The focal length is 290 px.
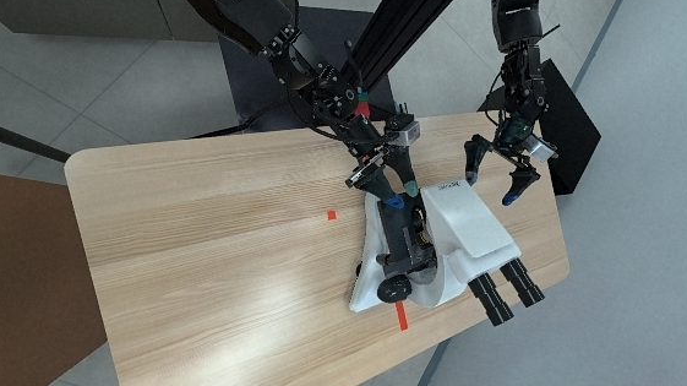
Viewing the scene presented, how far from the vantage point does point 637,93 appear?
1.488m

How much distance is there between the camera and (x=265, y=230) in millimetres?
642

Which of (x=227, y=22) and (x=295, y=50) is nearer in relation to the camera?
(x=227, y=22)

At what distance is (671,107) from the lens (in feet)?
4.069

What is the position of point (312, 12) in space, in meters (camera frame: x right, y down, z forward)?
(-0.076, -0.562, 0.982)

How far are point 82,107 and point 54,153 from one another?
559mm

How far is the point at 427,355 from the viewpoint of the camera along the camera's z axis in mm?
1496

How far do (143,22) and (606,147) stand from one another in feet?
7.238

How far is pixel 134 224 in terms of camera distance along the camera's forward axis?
1.925 feet

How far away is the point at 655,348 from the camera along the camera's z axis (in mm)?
742

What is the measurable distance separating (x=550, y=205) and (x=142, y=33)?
161.4 centimetres

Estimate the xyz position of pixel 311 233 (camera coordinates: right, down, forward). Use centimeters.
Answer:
(-5.9, 9.4, 66.6)

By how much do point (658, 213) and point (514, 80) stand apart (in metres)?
1.074

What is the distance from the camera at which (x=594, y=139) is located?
1438mm

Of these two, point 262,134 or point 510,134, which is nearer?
point 510,134

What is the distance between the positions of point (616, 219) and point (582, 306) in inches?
17.41

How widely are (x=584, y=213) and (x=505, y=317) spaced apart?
1390 millimetres

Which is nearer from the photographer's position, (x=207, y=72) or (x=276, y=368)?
(x=276, y=368)

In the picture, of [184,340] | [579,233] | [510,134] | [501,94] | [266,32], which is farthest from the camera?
[501,94]

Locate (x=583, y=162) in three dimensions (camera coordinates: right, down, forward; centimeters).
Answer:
(130.9, -16.5, 139.0)

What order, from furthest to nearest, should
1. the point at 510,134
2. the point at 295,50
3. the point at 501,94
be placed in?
the point at 501,94
the point at 510,134
the point at 295,50

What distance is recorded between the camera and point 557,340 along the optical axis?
1.007 metres

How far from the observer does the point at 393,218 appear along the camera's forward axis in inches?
20.52
